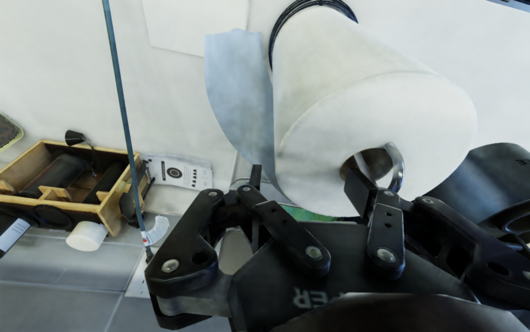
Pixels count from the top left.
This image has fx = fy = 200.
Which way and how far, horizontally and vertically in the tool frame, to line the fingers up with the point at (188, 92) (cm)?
20.8 cm left and 4.2 cm up
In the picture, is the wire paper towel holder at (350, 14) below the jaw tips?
No
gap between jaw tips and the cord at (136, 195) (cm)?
39.0 cm
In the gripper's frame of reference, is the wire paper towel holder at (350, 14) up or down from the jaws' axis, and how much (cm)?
16.5 cm up
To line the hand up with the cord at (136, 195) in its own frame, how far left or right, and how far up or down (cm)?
29.9 cm left and 15.0 cm down
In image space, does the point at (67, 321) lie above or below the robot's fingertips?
Below
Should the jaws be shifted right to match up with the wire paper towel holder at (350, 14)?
Yes
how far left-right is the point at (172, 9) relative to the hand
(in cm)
19.6 cm left
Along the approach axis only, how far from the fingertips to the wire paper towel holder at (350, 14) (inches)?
9.8 in
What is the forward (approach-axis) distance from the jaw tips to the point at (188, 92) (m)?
0.326 m
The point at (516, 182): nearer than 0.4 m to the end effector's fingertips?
Yes
